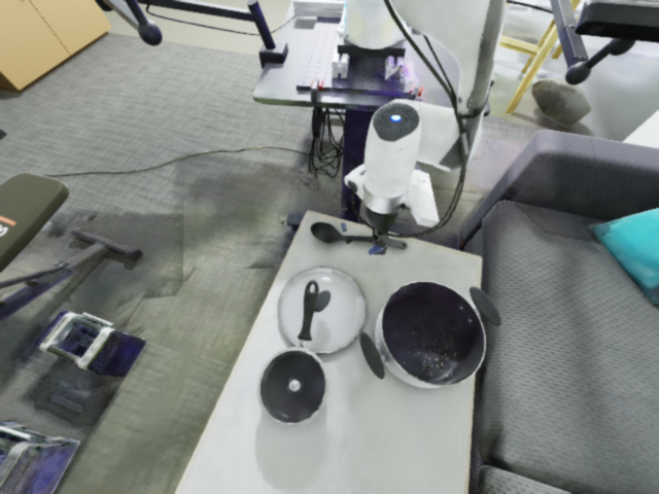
(1) Which is nearer to the camera, would you say: the small black saucepan located at column 309, row 298 or the black ladle located at column 323, row 228?
Solution: the small black saucepan
(2) The cookware located at column 288, row 379 — how wide is it in reality?
Solution: 14.9 cm
(3) Before I do anything, I need to know how wide the black pot located at column 425, row 344 is.
Solution: 23.7 cm
